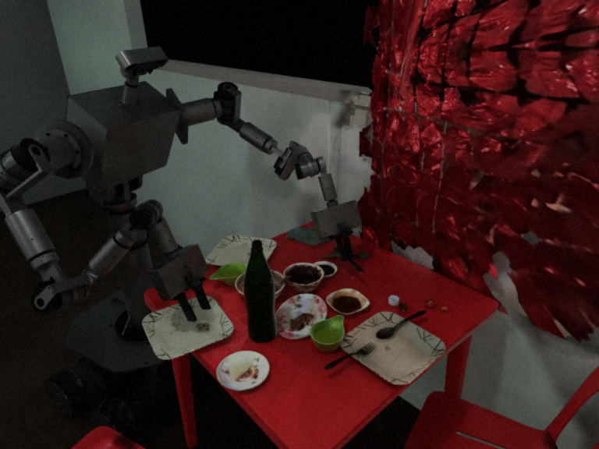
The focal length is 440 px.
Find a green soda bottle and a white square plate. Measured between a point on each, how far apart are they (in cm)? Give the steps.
Green soda bottle: at (260, 313), depth ≈ 109.0 cm
White square plate: at (394, 355), depth ≈ 108.5 cm
Gap across the image ≈ 35.1 cm
Depth gap = 109.0 - 108.5 = 0.5 cm
Total distance = sqrt(gap across the image^2 + depth gap^2) = sqrt(35.1^2 + 0.5^2) = 35.1 cm
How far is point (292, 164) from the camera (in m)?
1.574
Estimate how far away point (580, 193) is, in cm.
103.6
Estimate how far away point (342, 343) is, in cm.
110.1
